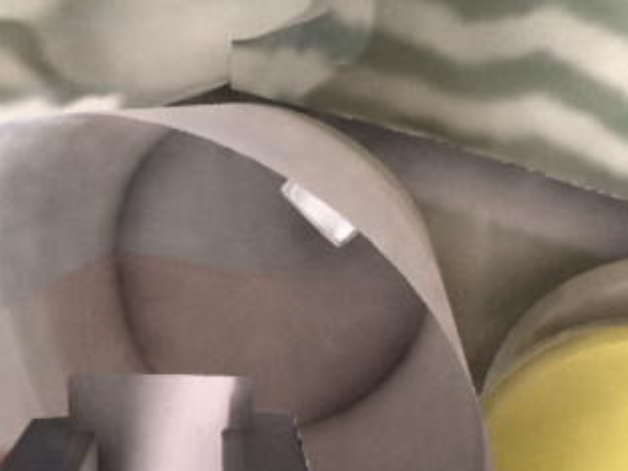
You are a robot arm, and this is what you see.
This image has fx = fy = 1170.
i need the depth for point (103, 387)
I need it in millimetres. Format: JSON Answer: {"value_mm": 103}
Give me the range from the camera to point (496, 115). I need it in millimetres. Format: JSON Answer: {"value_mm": 217}
What distance is point (363, 389) from the camera at? I need it in millimetres. Format: JSON Answer: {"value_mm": 236}
What distance separates point (182, 319) from point (363, 389)? I need it in millimetres. Format: JSON Answer: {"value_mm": 39}
the camera and point (341, 401) more than 100 millimetres apart? Format: JSON Answer: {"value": true}
what depth is point (230, 457) at
I need it in millimetres. Format: JSON Answer: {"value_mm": 93}
If I'm looking through this camera, how far away is point (182, 319)? I need it in millimetres. Format: JSON Answer: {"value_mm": 237}
What's the as-the-crow-flies distance from point (341, 401) to point (103, 387)? I need it in millimetres. Format: JSON Answer: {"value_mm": 138}
